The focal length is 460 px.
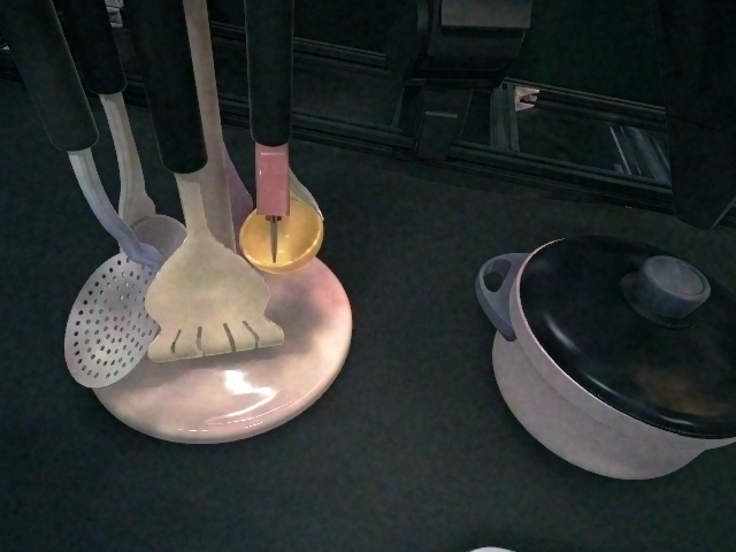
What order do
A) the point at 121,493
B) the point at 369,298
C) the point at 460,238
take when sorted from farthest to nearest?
the point at 460,238
the point at 369,298
the point at 121,493

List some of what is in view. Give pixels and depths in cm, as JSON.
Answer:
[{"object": "toy pot lid", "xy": [596, 307], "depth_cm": 19.8}, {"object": "hanging utensil", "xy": [271, 114], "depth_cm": 14.5}, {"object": "toy skimmer", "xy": [28, 48], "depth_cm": 11.9}, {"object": "toy slotted turner", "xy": [207, 274], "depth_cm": 16.4}]

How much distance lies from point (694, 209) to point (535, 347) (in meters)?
0.079

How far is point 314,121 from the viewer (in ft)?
1.282

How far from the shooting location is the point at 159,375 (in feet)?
0.711

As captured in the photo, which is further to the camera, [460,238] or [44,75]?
[460,238]

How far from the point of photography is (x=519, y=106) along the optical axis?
0.500m

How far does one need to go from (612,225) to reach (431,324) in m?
0.193

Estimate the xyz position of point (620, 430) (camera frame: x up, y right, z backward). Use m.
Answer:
(-0.060, 0.098, -0.180)

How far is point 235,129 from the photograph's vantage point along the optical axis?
0.405 meters

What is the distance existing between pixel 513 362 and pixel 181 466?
157mm

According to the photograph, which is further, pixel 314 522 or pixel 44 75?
pixel 314 522

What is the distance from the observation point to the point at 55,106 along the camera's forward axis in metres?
0.130

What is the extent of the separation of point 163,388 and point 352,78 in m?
0.409

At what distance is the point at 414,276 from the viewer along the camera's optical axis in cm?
29.8

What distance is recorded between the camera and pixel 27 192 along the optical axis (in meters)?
0.314

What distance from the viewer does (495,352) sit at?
24.3 centimetres

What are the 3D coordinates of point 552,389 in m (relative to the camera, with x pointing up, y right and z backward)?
(-0.049, 0.080, -0.198)
